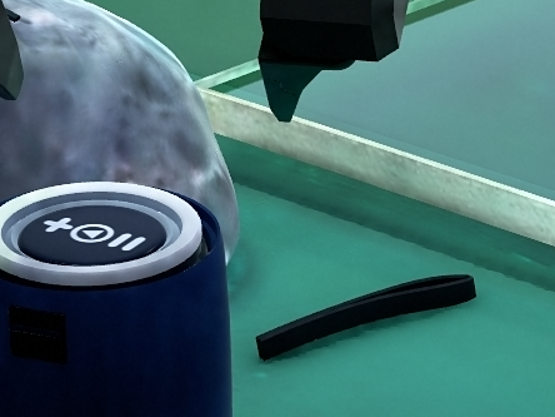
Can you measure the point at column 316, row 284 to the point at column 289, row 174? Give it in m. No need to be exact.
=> 0.1 meters
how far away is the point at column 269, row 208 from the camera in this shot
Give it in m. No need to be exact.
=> 1.4 meters
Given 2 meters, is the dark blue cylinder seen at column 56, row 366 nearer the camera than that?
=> yep
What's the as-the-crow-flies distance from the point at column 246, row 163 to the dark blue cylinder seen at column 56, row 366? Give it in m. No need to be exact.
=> 0.3 meters
